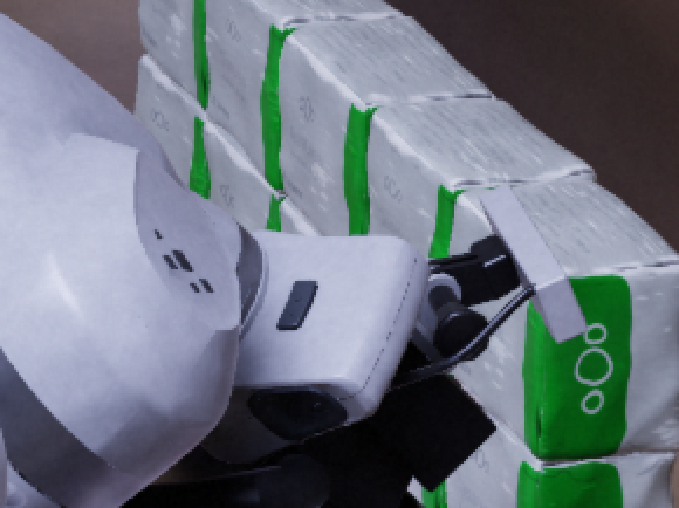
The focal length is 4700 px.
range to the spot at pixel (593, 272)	5.7 feet
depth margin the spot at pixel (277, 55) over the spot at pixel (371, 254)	1.5 feet
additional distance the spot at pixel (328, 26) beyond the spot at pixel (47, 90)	1.6 feet
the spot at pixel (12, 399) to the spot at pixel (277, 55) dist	2.0 feet
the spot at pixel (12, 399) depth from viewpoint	4.6 feet
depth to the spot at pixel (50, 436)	4.7 feet
